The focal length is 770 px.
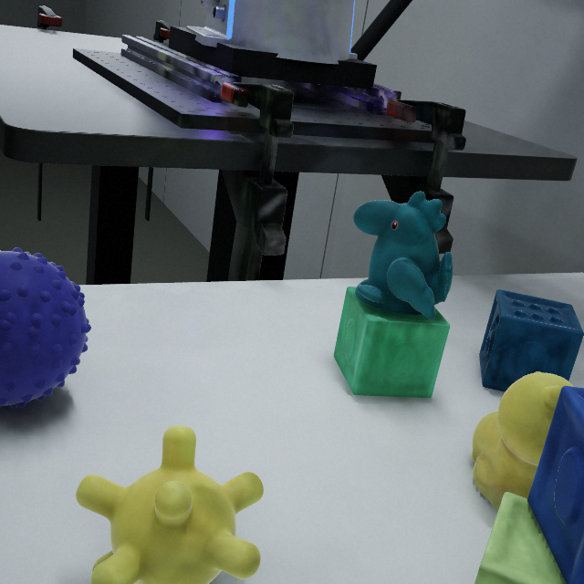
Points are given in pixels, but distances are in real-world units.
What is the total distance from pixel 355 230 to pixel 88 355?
1517 mm

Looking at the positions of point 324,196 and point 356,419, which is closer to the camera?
point 356,419

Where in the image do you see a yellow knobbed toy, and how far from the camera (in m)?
[182, 505], 0.267 m

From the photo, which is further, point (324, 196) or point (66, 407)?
point (324, 196)

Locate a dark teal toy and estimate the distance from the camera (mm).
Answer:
(409, 237), 464 mm

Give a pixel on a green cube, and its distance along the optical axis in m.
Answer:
(363, 334), 0.475 m

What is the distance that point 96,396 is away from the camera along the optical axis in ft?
1.443

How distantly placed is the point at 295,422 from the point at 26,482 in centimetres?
15.4

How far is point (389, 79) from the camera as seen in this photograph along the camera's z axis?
180.1 cm

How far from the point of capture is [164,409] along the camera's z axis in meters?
0.438

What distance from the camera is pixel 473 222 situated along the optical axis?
5.073 feet

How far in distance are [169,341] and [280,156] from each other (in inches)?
9.11

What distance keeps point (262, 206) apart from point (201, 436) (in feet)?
0.918

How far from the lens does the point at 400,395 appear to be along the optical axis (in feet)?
1.617

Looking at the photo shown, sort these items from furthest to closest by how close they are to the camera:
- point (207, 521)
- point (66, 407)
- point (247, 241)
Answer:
1. point (247, 241)
2. point (66, 407)
3. point (207, 521)

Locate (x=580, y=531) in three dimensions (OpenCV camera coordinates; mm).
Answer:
(99, 82, 265)

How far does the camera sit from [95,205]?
1418 millimetres

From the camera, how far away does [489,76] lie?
1.489 metres

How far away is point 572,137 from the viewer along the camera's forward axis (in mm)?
1307

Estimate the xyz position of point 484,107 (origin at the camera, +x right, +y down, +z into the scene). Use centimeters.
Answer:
(37.7, -36.1, 150.4)
